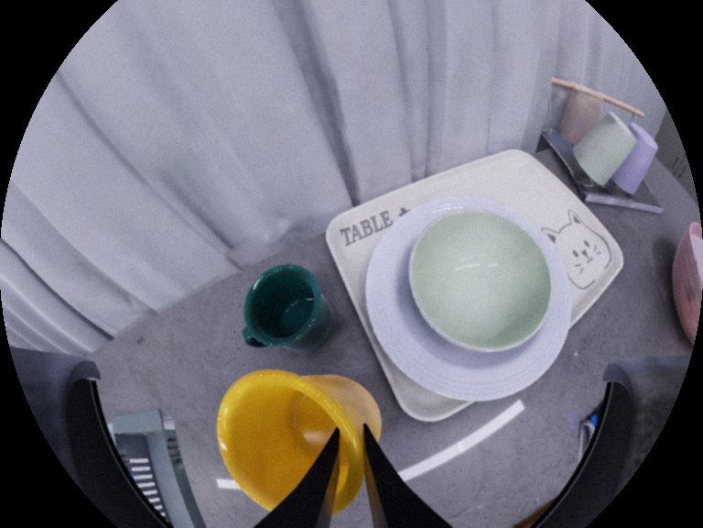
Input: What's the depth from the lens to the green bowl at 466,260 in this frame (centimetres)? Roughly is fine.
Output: 25 centimetres
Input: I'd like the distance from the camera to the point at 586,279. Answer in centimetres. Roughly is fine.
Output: 21 centimetres
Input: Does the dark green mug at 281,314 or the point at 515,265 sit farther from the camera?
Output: the dark green mug at 281,314
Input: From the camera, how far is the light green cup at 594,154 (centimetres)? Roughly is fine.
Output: 21 centimetres
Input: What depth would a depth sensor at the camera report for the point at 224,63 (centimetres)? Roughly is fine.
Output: 14 centimetres
